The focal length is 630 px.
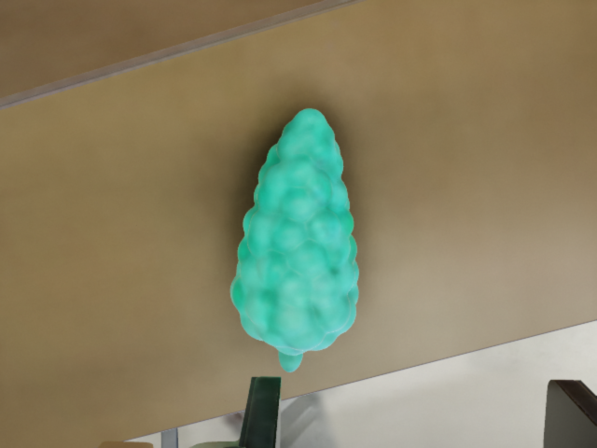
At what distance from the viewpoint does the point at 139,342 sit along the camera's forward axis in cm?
24.7

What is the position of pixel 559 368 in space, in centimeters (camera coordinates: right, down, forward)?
(54.8, 30.3, 132.9)

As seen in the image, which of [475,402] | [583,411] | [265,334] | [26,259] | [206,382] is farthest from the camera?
[475,402]

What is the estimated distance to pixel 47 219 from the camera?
8.69 inches

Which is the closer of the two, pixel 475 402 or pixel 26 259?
pixel 26 259

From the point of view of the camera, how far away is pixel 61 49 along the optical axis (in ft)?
1.06

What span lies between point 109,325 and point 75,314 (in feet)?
0.04

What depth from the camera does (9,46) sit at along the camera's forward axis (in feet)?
1.05

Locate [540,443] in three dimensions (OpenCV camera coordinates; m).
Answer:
(0.545, 0.494, 1.421)

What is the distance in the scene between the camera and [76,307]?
9.37 inches

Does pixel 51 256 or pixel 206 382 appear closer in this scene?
pixel 51 256

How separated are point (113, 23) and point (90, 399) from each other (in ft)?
0.60

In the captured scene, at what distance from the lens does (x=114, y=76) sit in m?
0.20

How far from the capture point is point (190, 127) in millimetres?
208

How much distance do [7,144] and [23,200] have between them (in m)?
0.02

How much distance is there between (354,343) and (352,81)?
106mm

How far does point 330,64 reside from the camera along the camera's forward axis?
201mm
